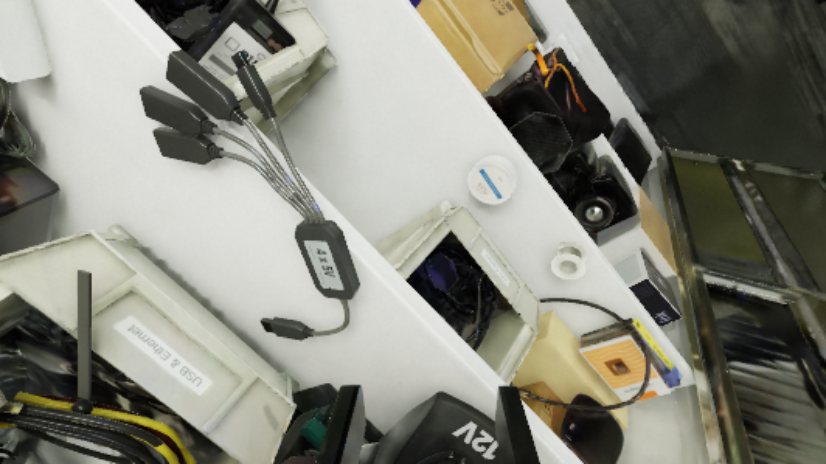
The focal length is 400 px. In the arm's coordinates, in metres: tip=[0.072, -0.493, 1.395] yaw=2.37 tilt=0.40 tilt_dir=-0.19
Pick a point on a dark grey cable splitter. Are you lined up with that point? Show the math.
Dark grey cable splitter: at (333, 253)
Going straight down, the gripper lands at: (597, 8)
Offset right in the image ≈ -0.091 m
Offset up in the image ≈ -0.008 m
Image right, in the arm's axes = (cos(yaw), sin(yaw)) = (cos(2.37), sin(2.37)) = (-0.717, 0.697)
Image up, in the arm's axes = (-sin(yaw), cos(yaw)) = (-0.697, -0.717)
Move = offset right × image right + offset up × image up = -0.091 × (-0.717, 0.697) + (-0.008) × (-0.697, -0.717) = (0.071, -0.058) m
Target = tip + move = (0.072, -0.493) + (0.071, -0.058) = (0.143, -0.551) m
Distance to move = √(0.071² + (-0.058)²) = 0.092 m
Lined up (within 0.02 m)? 0.092 ≥ 0.02, so no
